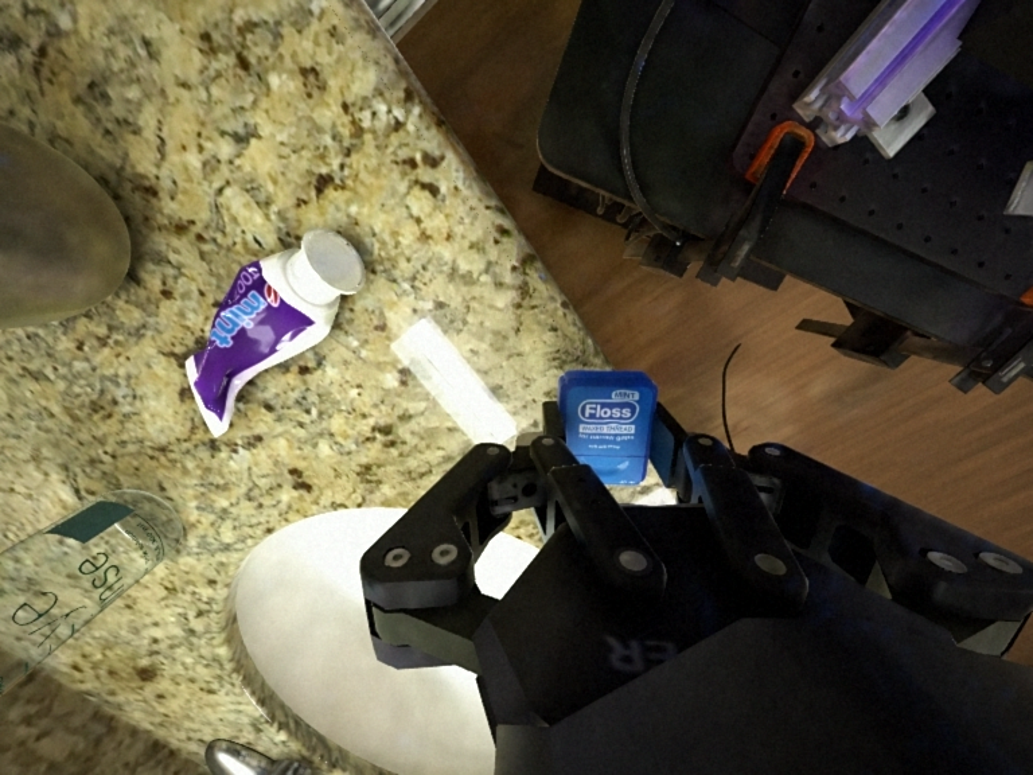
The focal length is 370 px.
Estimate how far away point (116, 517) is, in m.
0.225
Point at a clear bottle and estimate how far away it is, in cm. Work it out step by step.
Location: (66, 594)
Edges: (30, 535), (96, 614)
Size in pixels = sqrt((96 - 30)**2 + (614 - 535)**2) = 103 px
True size ~ 5.6 cm
Distance from the camera = focal length * true size / size in pixels = 370 * 5.6 / 103 = 20.1 cm
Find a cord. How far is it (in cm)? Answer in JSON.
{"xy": [644, 207], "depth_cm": 27.5}
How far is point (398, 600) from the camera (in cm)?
7.3
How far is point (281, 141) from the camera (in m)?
0.177
